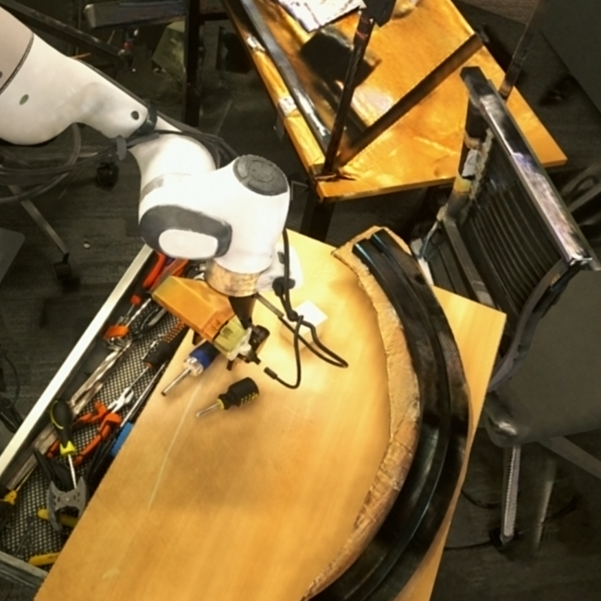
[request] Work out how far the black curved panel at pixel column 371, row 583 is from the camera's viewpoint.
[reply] As far as I can tell, the black curved panel at pixel column 371, row 583 is 1.0 m from the camera.
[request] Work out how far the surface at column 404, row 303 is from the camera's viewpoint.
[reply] As far as I can tell, the surface at column 404, row 303 is 1.3 m from the camera.
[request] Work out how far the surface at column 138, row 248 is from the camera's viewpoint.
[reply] As far as I can tell, the surface at column 138, row 248 is 2.5 m from the camera.
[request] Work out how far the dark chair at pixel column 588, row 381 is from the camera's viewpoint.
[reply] As far as I can tell, the dark chair at pixel column 588, row 381 is 1.8 m from the camera.
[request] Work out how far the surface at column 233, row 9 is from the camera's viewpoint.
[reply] As far as I can tell, the surface at column 233, row 9 is 2.0 m from the camera.
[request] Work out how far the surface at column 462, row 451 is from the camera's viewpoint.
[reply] As far as I can tell, the surface at column 462, row 451 is 1.1 m from the camera.
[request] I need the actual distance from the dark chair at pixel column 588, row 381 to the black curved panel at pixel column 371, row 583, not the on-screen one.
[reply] The Euclidean distance from the dark chair at pixel column 588, row 381 to the black curved panel at pixel column 371, row 583 measures 1.0 m.
